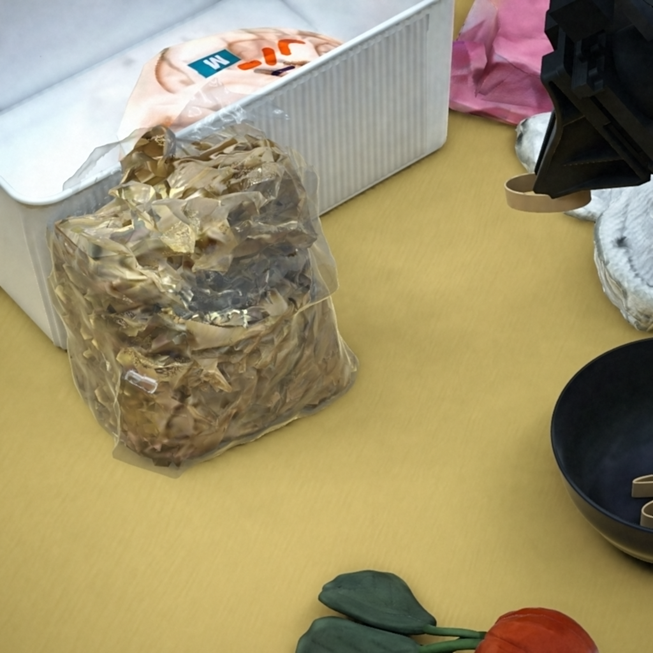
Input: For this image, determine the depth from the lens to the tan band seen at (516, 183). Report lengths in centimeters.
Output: 140
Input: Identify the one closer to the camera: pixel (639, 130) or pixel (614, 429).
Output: pixel (639, 130)
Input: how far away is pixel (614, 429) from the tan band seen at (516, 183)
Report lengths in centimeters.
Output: 22
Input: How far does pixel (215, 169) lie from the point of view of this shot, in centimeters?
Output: 145
